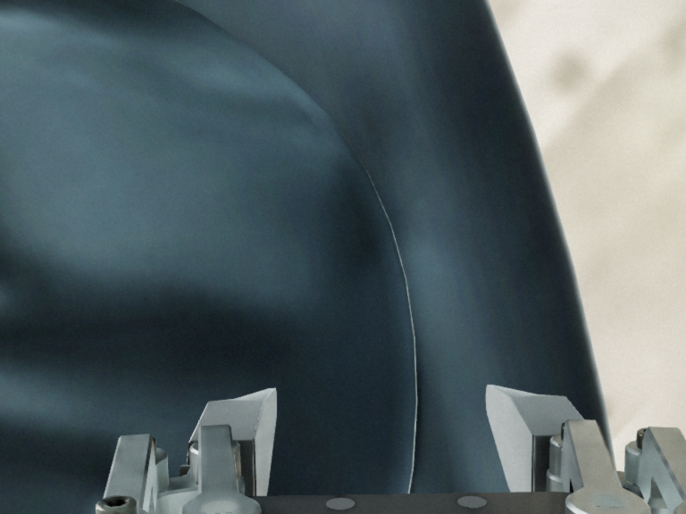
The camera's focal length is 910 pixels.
Prompt: Which has the lower depth value, the spot at [549, 120] or the spot at [307, 241]?
Response: the spot at [307, 241]

Prompt: I'm wondering how far the spot at [313, 484] is from the spot at [111, 54]. (Unit: cm) Roughly is fine.
Response: approx. 16 cm

Prompt: Please tell me the depth of the spot at [111, 54] as seen from the camera. (Unit: cm) Roughly is fine.
Response: approx. 30 cm

